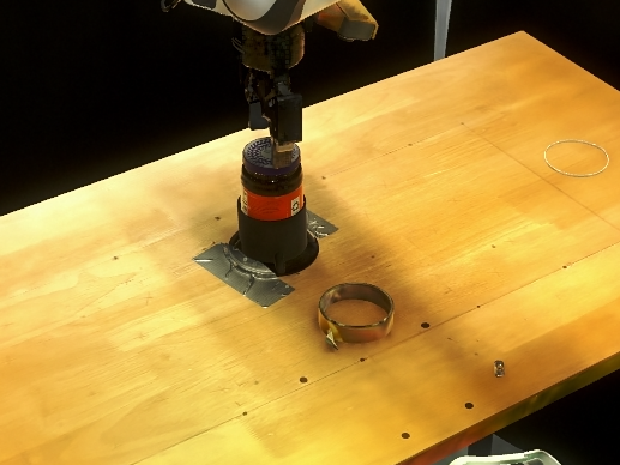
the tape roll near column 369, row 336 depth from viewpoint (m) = 1.6
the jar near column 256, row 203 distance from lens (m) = 1.7
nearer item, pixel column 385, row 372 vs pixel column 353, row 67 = pixel column 385, row 372
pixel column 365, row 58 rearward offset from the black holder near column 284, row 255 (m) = 0.7
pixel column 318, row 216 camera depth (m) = 1.8
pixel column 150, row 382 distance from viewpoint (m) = 1.6
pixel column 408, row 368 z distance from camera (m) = 1.6
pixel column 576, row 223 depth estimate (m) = 1.8
